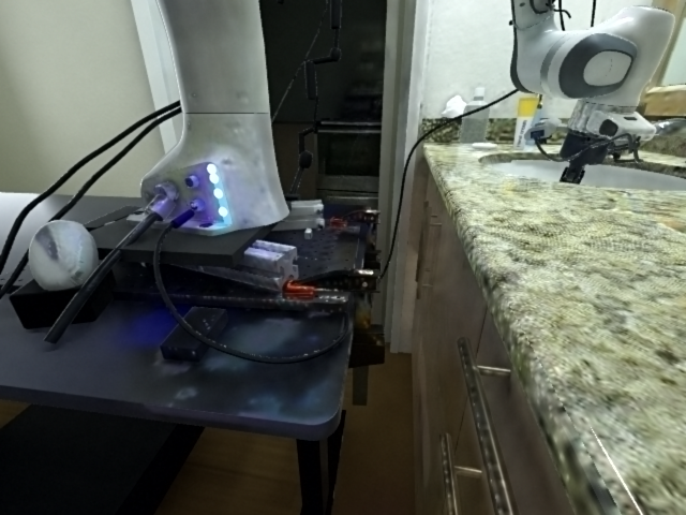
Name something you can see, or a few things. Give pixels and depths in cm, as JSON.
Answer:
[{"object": "clear container", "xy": [473, 127], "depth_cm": 96.0}, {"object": "black cable", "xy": [183, 322], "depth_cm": 28.0}]

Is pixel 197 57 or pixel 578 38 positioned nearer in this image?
pixel 197 57

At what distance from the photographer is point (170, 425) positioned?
0.885m

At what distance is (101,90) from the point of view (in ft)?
3.878

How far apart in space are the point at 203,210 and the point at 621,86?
665mm

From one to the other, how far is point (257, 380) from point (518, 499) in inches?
8.08

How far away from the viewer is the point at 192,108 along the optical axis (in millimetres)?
376

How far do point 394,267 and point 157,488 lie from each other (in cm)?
101.8

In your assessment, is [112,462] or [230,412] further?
[112,462]

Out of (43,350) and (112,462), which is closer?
(43,350)

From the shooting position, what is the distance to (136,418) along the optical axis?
904mm

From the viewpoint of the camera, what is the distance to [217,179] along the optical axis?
1.259 ft

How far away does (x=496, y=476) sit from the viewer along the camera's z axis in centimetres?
16.6

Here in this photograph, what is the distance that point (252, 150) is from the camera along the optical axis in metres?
0.403

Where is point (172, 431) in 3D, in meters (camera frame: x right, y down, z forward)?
(-0.468, 0.477, 0.868)

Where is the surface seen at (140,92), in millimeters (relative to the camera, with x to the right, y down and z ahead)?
(-738, -601, 1159)

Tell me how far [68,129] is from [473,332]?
166.0 cm

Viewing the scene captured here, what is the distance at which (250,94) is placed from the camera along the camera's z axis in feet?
1.250
